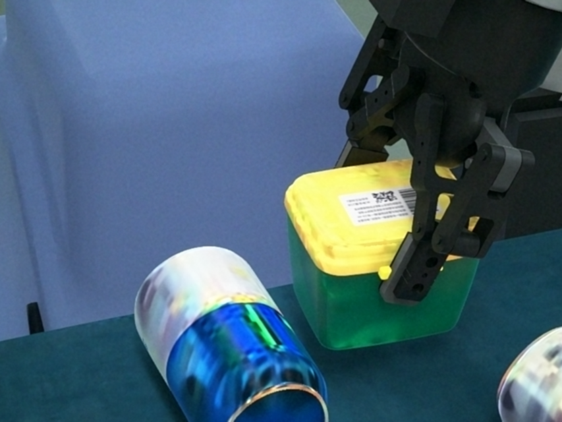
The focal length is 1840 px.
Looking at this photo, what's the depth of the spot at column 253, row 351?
The camera is 859 mm from the spot at column 253, row 351.
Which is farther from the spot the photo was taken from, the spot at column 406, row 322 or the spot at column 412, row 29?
The spot at column 406, row 322 lies farther out.
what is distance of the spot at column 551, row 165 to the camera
Maybe 1180 mm.
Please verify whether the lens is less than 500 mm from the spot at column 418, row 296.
no
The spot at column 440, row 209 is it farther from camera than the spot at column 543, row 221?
no
